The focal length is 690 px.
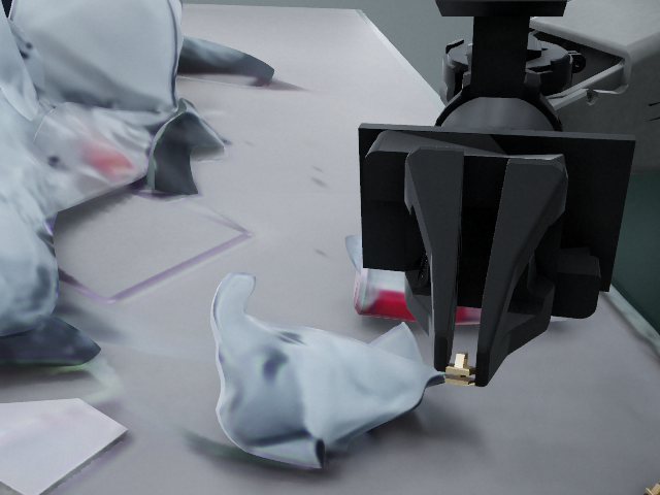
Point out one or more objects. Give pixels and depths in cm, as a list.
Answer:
- dark grey scrap [227, 68]: 111.9 cm
- gold slider [460, 370]: 19.6 cm
- white paper slip [26, 443]: 30.5 cm
- crumpled white rag [296, 421]: 28.7 cm

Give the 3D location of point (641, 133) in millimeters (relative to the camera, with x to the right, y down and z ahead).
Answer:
(164, -60, 364)

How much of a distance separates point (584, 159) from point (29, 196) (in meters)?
0.377

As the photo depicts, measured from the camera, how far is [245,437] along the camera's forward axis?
0.953 ft

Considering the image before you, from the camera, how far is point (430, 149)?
0.243 metres

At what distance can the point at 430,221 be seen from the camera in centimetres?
22.2

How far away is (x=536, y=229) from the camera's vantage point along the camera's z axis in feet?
0.719

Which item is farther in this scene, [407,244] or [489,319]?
[407,244]

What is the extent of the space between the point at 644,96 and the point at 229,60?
2.851 ft

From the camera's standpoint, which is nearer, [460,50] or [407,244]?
[407,244]

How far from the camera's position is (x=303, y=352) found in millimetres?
295

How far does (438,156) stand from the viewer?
240 mm

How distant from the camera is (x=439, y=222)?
0.221 m

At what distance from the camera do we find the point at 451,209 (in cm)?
22.4

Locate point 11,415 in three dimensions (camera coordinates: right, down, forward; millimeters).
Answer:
(-148, 78, 323)

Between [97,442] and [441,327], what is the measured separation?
0.186m

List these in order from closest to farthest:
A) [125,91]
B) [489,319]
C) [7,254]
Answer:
[489,319] < [7,254] < [125,91]

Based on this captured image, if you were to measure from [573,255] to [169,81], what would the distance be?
0.656 meters
